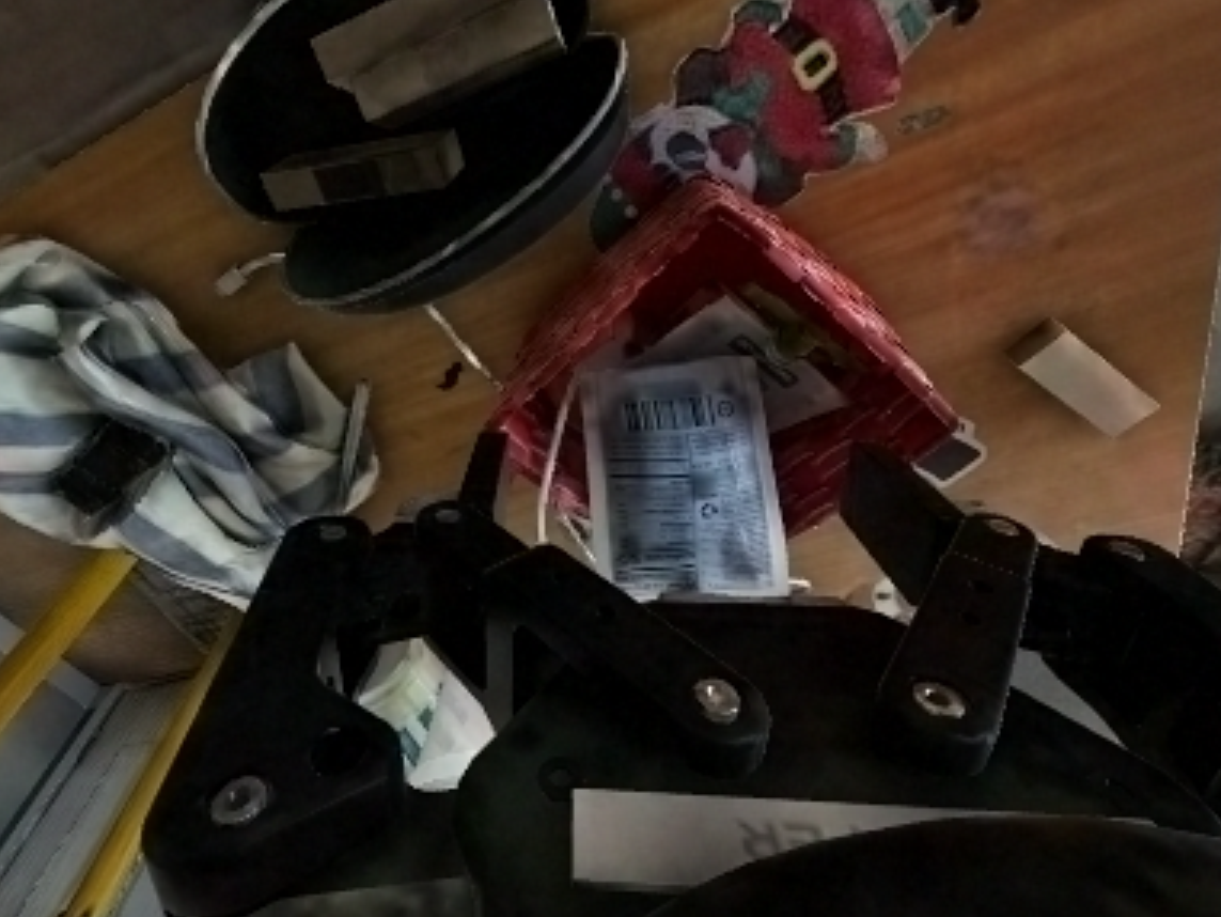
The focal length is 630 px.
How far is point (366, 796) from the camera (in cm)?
6.3
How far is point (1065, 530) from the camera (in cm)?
37.5
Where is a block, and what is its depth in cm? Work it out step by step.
Pixel: (309, 174)
Opposite edges: (266, 187), (461, 155)
Span in pixels = √((461 − 266)² + (187 − 155)²) = 198 px
Real span ≈ 7.9 cm
Depth = focal length × real span / span in pixels = 630 × 7.9 / 198 = 25.1 cm
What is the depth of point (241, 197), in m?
0.26
